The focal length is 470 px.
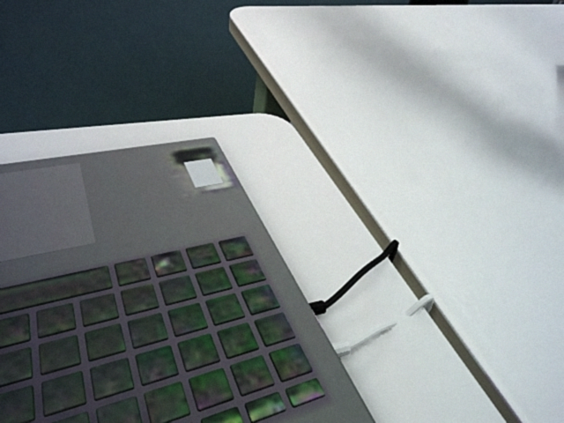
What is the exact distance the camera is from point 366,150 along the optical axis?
0.38 metres

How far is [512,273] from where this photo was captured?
298mm

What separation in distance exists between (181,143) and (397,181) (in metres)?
0.16

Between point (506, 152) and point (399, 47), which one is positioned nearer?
point (506, 152)

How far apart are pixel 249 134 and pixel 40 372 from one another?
229 mm

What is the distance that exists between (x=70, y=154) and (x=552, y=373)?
1.064ft

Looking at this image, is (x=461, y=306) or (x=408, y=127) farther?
(x=408, y=127)

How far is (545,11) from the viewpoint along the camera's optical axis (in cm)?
71.5

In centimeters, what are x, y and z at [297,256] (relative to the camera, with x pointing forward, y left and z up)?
(28.4, -0.9, -2.7)

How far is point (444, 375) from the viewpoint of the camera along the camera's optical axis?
238mm

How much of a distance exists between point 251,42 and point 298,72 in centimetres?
7.3

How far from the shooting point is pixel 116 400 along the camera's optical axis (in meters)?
0.19

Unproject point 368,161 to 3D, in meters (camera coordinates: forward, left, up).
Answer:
(0.365, -0.068, 0.039)

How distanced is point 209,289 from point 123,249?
0.05 meters

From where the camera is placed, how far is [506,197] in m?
0.35

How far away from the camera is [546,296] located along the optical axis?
287mm

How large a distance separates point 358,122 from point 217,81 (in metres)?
1.65

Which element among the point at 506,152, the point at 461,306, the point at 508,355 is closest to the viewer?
the point at 508,355

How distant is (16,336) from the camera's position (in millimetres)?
207

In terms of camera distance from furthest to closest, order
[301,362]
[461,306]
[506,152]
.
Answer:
1. [506,152]
2. [461,306]
3. [301,362]

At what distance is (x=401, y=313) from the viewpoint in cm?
26.3

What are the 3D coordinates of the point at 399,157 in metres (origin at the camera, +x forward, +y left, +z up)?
(0.376, -0.094, 0.043)

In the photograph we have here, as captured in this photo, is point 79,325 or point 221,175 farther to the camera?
point 221,175
